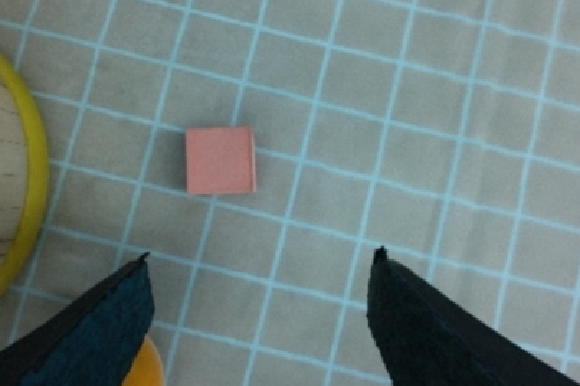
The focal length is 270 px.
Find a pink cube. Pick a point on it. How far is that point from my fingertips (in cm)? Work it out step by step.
Where the fingertips would meet: pixel (260, 279), depth ≈ 8.5 cm
Pink cube: pixel (228, 149), depth ≈ 13.9 cm
Ahead = object depth - fingertip depth = 13.9 - 8.5 = 5.4 cm
Right of the fingertips ≈ -1.8 cm
Down from the fingertips ≈ -4.5 cm
Distance = sqrt(ahead^2 + right^2 + down^2) = sqrt(5.4^2 + (-1.8)^2 + (-4.5)^2) = 7.3 cm
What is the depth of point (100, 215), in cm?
17.0
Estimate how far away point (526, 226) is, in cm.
17.3
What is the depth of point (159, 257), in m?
0.170
